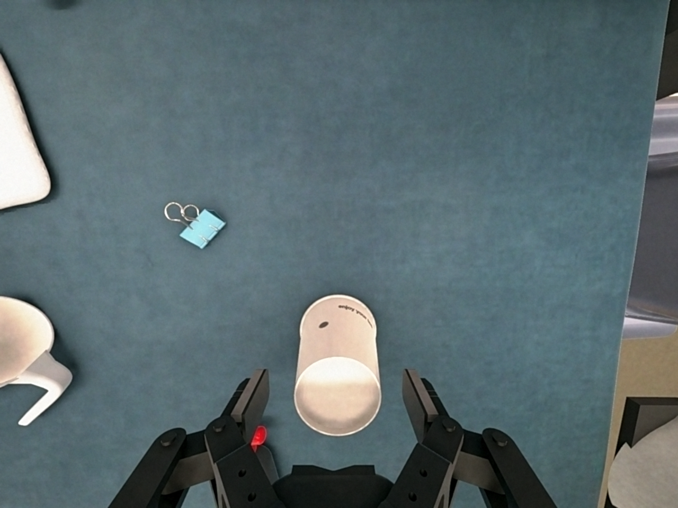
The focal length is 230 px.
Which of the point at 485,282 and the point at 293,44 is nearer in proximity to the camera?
the point at 293,44

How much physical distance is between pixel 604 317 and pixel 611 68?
0.733ft

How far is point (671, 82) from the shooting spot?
0.277m

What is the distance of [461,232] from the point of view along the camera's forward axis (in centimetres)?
21.7

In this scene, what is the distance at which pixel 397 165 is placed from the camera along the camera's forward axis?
0.684 ft

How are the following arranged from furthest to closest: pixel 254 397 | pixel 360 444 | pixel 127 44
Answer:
pixel 360 444
pixel 127 44
pixel 254 397

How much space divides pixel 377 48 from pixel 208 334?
0.300m

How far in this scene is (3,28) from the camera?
0.193 meters

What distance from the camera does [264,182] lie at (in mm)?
210

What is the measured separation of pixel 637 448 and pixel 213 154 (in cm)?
50.2

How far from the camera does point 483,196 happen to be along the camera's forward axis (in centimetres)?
21.2

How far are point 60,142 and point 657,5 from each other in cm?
51.7

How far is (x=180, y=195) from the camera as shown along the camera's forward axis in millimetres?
212

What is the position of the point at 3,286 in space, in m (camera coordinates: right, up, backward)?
(-0.321, -0.031, -0.223)

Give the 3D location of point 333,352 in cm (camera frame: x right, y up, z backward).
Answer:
(-0.3, -6.1, -14.3)

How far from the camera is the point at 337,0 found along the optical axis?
190mm

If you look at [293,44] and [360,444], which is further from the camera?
[360,444]

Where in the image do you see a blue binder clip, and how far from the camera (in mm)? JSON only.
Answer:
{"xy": [206, 229], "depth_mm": 207}

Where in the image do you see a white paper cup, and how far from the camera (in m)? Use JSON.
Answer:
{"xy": [326, 347], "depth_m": 0.149}
